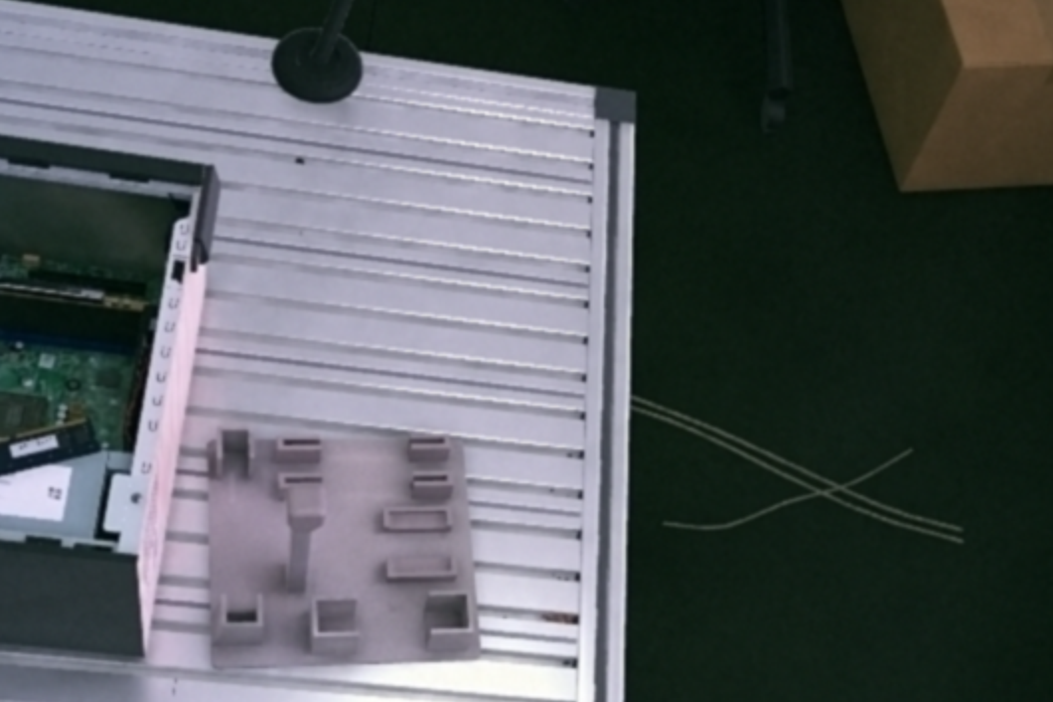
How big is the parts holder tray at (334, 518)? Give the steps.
True size ≈ 21.7 cm
Edges: (208, 547), (472, 543)
Size in the image = sqrt((472 - 208)^2 + (547 - 543)^2) = 264 px
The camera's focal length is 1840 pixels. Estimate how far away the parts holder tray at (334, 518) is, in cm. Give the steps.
Distance = focal length * true size / size in the image = 1840 * 21.7 / 264 = 151.2 cm
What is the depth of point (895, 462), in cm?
265.4
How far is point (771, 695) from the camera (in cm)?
245.0
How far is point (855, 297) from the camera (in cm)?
277.7
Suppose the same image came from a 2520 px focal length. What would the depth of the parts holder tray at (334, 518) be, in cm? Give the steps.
Distance = focal length * true size / size in the image = 2520 * 21.7 / 264 = 207.1 cm
